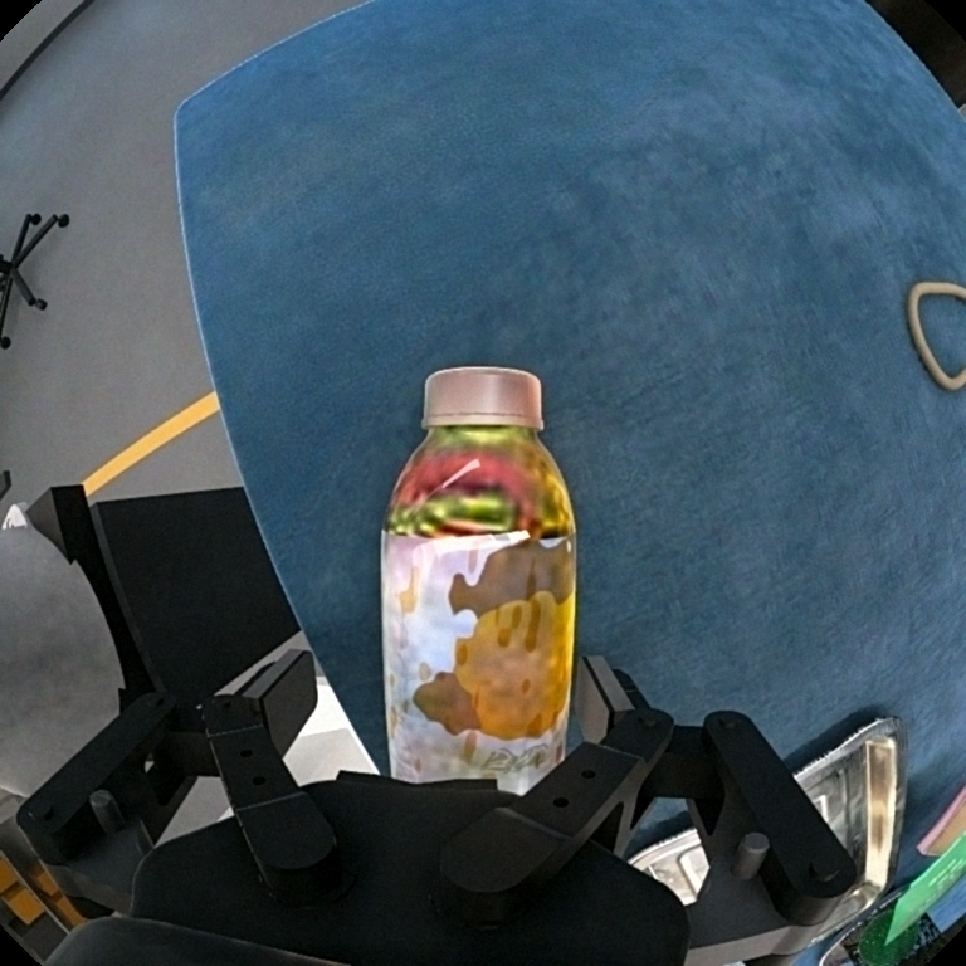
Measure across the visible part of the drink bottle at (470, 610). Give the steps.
Real size ≈ 5.6 cm
Edges: (381, 610), (574, 610)
Size in pixels = 574 - 381 = 193 px
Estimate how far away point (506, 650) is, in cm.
11.5
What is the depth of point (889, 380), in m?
0.151
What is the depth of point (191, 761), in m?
0.080
